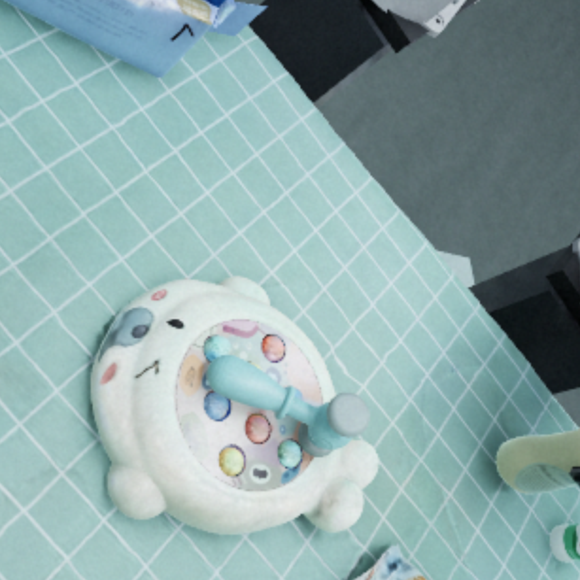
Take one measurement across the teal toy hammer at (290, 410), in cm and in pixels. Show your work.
Physical size: about 12.1 cm
Endpoints: (209, 385), (362, 433)
Size in the image = sqrt((362 - 209)^2 + (433 - 385)^2) = 160 px
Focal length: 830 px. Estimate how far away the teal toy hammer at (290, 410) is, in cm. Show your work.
Distance = focal length * physical size / size in the image = 830 * 12.1 / 160 = 62.8 cm
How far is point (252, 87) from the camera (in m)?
0.840
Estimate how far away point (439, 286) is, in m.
0.911
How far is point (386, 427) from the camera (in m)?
0.804
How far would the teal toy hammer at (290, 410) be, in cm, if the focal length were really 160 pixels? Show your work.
Distance = focal length * physical size / size in the image = 160 * 12.1 / 160 = 12.1 cm
